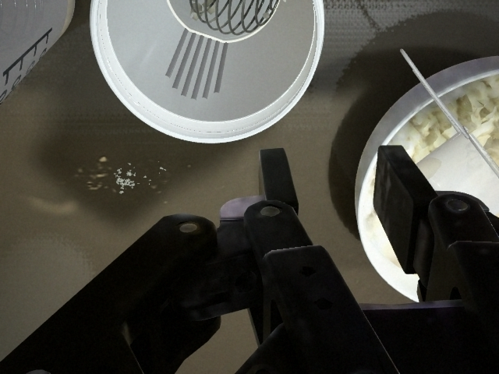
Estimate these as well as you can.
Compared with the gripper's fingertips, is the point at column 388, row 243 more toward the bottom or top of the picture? Bottom
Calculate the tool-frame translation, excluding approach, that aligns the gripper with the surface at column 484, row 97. Right 109 mm; down 20 mm
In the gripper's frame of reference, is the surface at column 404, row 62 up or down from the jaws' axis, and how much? Down 15 mm
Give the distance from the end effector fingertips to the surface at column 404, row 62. About 207 mm
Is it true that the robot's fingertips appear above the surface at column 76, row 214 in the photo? Yes
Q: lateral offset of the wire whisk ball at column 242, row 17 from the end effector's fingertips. Left 23 mm
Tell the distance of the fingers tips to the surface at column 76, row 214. About 279 mm
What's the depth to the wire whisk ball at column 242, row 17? About 287 mm
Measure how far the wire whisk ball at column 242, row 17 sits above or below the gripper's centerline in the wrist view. Up 22 mm
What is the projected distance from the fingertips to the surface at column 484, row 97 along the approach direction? About 133 mm
